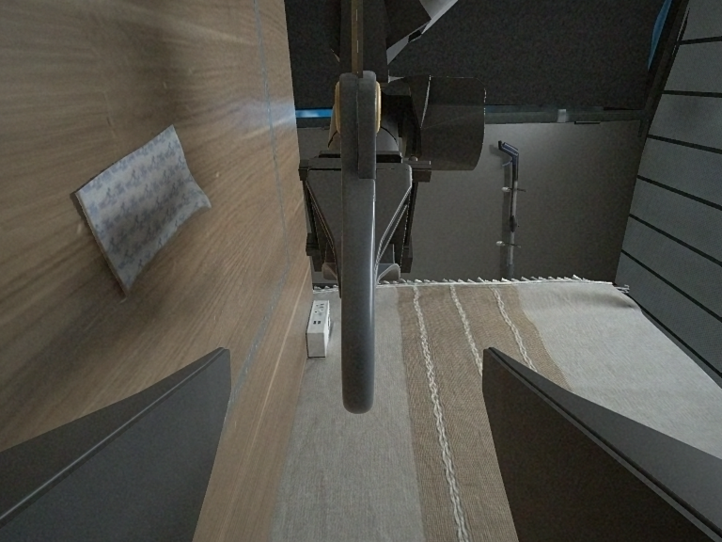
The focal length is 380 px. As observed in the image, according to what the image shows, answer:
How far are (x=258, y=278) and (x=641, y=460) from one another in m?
0.494

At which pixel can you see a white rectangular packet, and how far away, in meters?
(152, 184), 0.261 meters

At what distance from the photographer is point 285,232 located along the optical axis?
67.5 cm

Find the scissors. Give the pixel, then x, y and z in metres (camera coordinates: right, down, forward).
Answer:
(361, 393), at (0.000, 0.039, 0.119)

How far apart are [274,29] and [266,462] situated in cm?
67.5

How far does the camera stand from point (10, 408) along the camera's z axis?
160mm

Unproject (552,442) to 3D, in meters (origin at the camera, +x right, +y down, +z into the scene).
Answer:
(0.032, 0.029, 0.064)

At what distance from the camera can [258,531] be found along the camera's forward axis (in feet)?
1.614

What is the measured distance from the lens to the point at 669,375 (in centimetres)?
76.3

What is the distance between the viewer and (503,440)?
0.271 ft

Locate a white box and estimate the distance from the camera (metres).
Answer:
(321, 339), 0.857 metres

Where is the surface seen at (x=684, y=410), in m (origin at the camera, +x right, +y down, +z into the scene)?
(0.596, 0.257, 0.691)

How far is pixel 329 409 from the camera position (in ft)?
2.397

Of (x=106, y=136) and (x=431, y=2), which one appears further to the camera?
(x=431, y=2)

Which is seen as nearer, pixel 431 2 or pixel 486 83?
pixel 431 2

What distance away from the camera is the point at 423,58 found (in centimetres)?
169.6

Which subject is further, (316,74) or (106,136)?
(316,74)

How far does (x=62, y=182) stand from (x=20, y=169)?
0.023 metres

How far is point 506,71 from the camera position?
171.5 centimetres

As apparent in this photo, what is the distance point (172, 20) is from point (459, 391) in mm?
713
